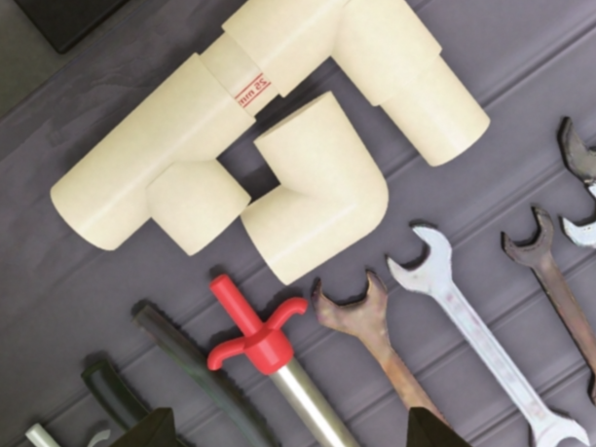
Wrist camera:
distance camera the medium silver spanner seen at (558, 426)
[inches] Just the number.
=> 12.0
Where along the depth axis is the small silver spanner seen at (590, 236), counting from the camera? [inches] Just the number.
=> 11.2
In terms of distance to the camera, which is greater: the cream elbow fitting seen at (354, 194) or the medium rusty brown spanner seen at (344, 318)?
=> medium rusty brown spanner
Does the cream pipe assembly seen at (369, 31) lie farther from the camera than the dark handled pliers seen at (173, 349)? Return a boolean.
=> False
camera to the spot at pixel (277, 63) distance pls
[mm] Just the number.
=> 230
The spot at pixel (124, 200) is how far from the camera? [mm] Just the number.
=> 238
